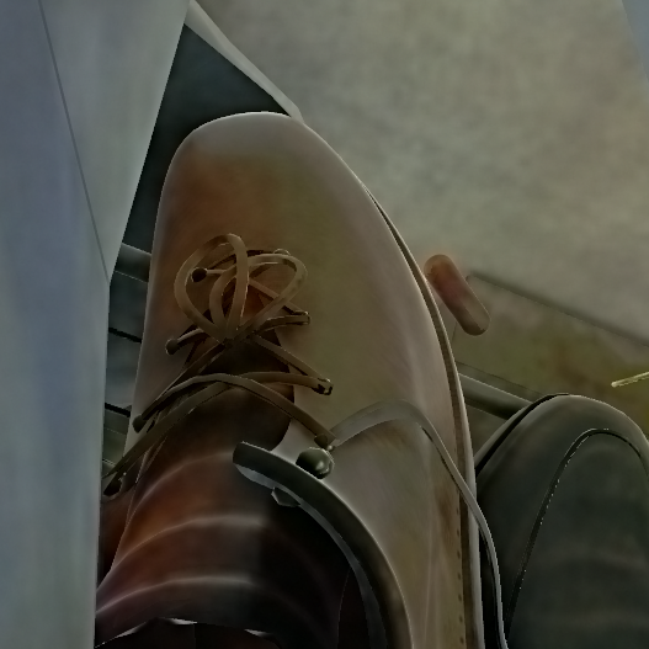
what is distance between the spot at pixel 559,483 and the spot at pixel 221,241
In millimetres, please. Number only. 145
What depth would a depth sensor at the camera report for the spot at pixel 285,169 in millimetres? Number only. 310
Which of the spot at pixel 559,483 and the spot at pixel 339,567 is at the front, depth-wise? spot at pixel 339,567
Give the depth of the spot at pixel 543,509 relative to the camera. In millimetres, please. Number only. 321
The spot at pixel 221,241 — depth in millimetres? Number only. 281
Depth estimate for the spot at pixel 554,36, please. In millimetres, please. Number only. 554
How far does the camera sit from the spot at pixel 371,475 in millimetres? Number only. 217
